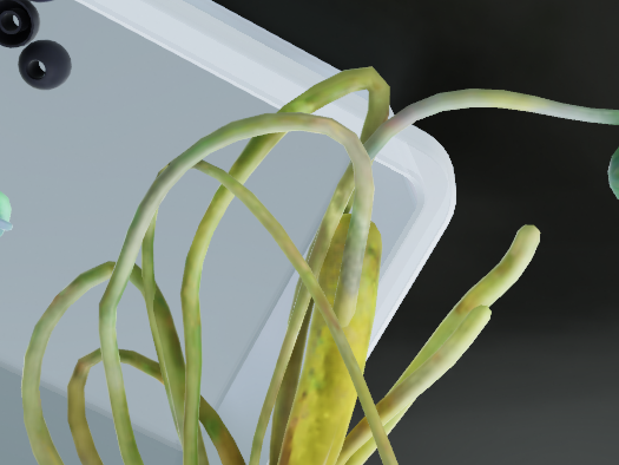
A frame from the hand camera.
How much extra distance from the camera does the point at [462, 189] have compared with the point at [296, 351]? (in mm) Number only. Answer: 134
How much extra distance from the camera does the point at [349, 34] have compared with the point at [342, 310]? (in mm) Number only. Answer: 130
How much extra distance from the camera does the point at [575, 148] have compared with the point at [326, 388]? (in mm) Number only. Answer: 135
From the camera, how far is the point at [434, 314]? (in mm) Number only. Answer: 234
